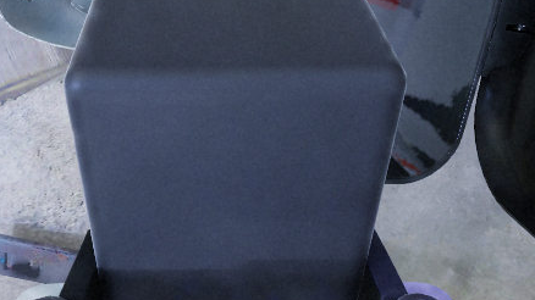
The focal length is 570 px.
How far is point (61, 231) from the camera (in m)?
1.059
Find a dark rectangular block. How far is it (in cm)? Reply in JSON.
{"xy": [227, 117], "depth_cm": 12.4}
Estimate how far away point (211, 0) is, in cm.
14.7
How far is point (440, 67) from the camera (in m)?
0.469
